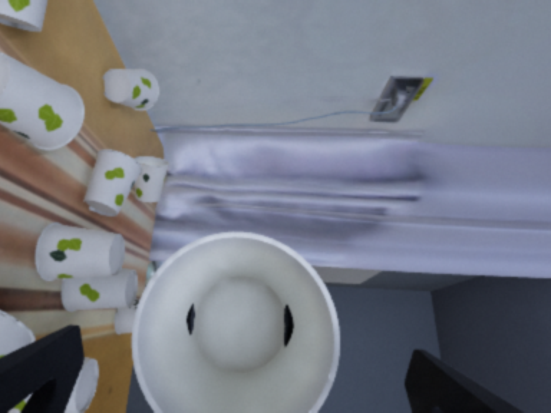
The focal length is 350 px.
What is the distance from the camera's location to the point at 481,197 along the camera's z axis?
2.763ft

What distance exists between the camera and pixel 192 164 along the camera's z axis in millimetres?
872

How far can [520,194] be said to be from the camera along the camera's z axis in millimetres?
852

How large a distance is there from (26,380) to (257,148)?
0.917 metres

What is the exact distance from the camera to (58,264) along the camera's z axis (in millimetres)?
382

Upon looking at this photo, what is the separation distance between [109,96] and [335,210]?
552mm

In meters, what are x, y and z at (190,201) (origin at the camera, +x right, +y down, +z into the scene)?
(-0.221, -0.013, 0.876)

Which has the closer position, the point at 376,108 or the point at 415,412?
the point at 415,412

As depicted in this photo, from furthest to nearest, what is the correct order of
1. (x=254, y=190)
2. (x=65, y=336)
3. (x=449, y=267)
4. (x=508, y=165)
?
(x=508, y=165) → (x=449, y=267) → (x=254, y=190) → (x=65, y=336)

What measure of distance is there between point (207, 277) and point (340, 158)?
776 millimetres

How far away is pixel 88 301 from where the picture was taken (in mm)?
444

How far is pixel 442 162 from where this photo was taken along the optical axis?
95.3cm

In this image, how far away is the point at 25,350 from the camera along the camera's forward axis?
0.078m

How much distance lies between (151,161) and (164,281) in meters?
0.653

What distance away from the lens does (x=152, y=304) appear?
128 millimetres

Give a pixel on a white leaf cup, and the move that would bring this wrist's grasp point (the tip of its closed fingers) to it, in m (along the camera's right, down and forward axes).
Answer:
(29, 109), offset (-0.207, -0.130, 0.181)

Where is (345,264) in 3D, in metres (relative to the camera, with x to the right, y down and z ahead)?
(0.167, 0.141, 0.864)

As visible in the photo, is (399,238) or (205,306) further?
(399,238)
